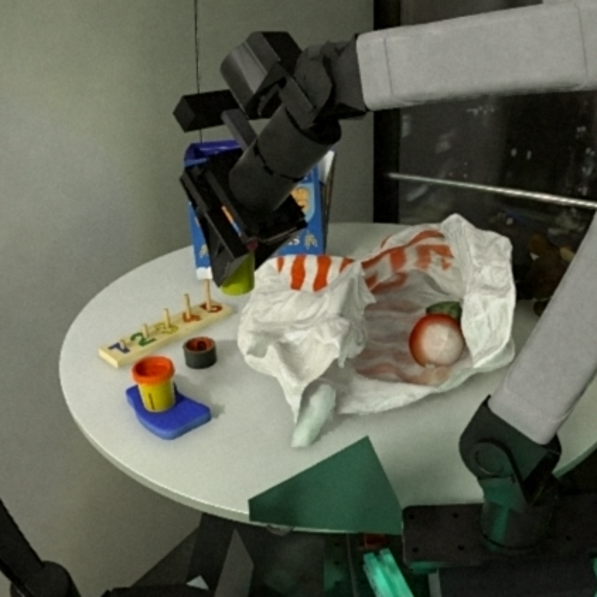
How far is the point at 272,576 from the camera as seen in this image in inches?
20.75

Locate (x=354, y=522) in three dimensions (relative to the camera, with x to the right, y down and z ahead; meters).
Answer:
(0.043, 0.184, 0.435)

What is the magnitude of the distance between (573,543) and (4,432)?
1156 millimetres

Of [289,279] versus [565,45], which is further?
[289,279]

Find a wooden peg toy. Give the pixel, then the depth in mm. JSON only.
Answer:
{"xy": [186, 319], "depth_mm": 865}

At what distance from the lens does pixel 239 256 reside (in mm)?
511

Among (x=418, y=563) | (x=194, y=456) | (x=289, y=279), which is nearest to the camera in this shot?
(x=418, y=563)

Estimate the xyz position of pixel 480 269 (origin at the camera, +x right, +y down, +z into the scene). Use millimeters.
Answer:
(217, -33, 647)

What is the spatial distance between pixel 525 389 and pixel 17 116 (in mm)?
1067

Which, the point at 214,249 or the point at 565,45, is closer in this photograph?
the point at 565,45

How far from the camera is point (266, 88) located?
44.4 centimetres

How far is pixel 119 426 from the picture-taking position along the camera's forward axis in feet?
2.106

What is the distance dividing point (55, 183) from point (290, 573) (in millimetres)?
954

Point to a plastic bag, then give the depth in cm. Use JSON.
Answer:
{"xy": [316, 331], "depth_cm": 59.4}

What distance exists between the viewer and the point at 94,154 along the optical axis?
1.200 m

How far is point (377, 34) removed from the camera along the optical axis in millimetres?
350

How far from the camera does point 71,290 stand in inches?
48.58

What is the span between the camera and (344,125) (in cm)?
207.7

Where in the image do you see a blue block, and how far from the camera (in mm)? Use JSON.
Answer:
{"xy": [188, 413], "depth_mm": 638}

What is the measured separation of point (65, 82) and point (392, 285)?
0.809 m
